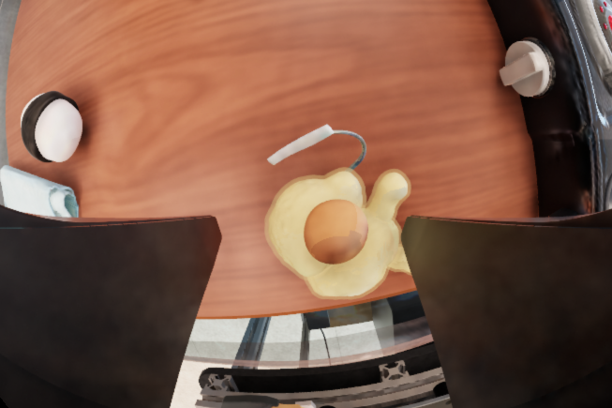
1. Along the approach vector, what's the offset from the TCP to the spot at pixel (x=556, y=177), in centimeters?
About 1.4 centimeters along the axis.
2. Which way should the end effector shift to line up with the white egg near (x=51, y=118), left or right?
For the white egg near (x=51, y=118), it's left.
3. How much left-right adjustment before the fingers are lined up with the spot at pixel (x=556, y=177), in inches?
For the spot at pixel (x=556, y=177): 5.1 inches to the right.
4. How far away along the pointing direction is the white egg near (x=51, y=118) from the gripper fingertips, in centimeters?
2.4 centimeters ahead.
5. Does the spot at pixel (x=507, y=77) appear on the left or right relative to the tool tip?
From what I can see, right.
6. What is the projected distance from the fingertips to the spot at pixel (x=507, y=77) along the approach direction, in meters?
Approximately 0.046 meters.
